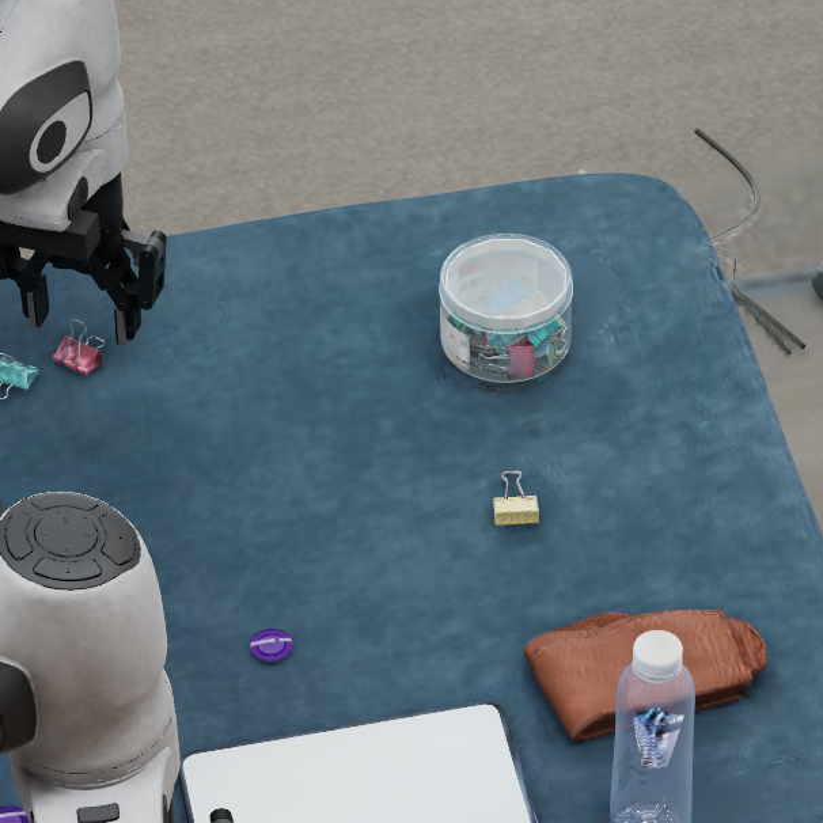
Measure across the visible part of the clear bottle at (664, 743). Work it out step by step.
Physical size ≈ 5.1 cm
Opposite edges: (615, 742), (692, 744)
Size in pixels = sqrt((692 - 615)^2 + (744 - 742)^2) = 77 px
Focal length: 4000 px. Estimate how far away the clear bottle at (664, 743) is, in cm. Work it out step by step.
Depth = focal length * physical size / size in pixels = 4000 * 5.1 / 77 = 264.9 cm
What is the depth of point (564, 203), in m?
3.213
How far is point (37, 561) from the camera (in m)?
1.983
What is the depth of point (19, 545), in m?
1.989
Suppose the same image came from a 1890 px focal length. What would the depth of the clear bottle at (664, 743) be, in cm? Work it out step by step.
Depth = focal length * physical size / size in pixels = 1890 * 5.1 / 77 = 125.2 cm
